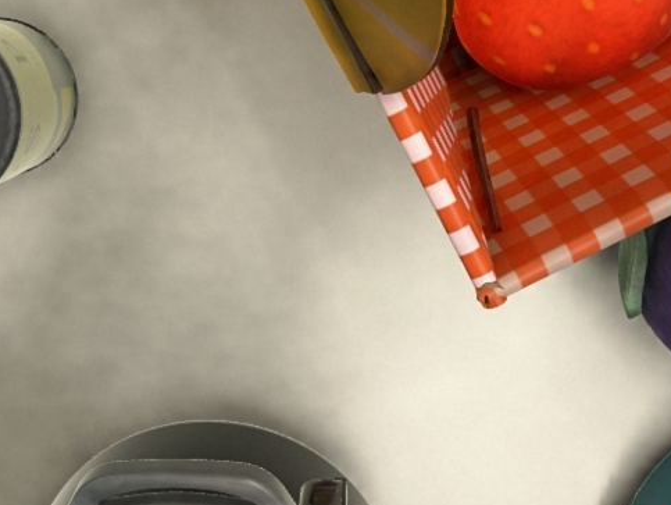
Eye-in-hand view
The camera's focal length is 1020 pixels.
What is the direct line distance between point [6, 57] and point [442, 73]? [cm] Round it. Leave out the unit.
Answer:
11
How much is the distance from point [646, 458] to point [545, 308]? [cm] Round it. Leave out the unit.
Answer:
6
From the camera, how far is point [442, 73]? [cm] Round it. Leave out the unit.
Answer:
27
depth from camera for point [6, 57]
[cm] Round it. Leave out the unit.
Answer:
23
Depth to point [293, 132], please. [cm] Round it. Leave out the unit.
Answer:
29
